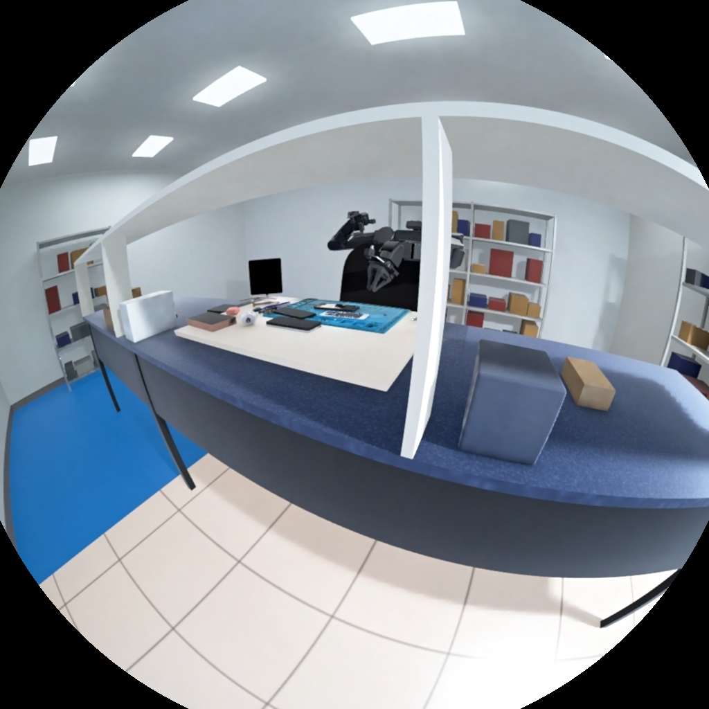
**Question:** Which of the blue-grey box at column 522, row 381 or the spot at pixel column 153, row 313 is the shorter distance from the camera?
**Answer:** The blue-grey box at column 522, row 381.

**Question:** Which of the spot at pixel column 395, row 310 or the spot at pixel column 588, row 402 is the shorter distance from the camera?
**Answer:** The spot at pixel column 588, row 402.

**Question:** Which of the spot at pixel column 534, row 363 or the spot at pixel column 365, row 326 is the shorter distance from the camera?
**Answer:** The spot at pixel column 534, row 363.

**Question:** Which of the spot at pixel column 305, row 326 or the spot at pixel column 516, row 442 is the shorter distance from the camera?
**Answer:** The spot at pixel column 516, row 442.

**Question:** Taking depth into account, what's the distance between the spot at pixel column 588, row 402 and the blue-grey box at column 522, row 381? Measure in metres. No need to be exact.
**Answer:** Around 0.35 m.

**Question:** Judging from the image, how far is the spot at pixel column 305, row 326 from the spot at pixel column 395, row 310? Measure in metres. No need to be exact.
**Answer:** Around 0.39 m.

